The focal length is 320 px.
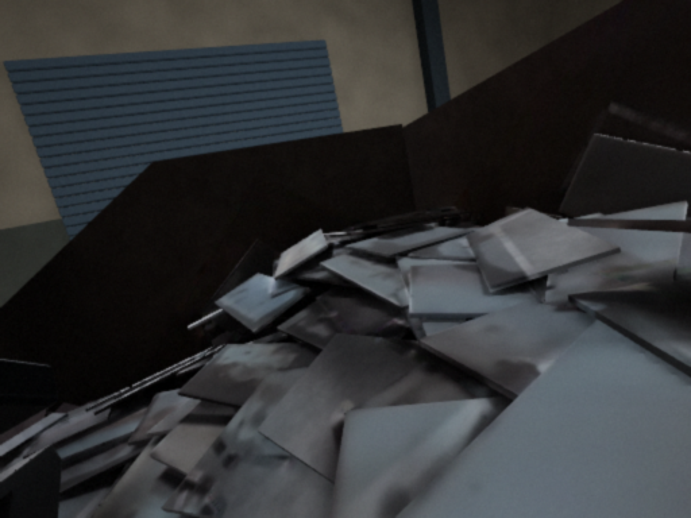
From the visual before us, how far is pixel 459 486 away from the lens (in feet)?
0.200

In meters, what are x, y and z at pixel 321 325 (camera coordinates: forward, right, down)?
(0.236, -0.017, 0.049)

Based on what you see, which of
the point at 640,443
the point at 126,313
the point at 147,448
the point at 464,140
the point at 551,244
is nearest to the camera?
the point at 640,443

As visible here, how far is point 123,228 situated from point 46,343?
15.5cm

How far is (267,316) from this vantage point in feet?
0.917

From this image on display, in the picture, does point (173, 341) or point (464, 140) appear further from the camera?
point (173, 341)

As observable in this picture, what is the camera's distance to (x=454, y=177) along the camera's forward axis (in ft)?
1.269

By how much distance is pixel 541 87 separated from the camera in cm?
25.8

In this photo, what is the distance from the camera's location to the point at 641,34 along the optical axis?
193 mm

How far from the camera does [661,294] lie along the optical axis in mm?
112

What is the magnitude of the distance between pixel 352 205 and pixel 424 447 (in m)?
0.390

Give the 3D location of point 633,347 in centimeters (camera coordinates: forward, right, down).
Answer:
(9.1, 8.2, 2.5)

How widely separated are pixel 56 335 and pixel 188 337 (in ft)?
0.453

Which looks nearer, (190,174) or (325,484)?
(325,484)

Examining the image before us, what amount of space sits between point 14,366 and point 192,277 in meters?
0.256

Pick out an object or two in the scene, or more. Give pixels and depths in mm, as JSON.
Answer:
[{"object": "flat metal plate", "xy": [506, 263], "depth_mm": 193}]

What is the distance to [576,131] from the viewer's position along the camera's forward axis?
24.1cm

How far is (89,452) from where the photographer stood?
248 millimetres
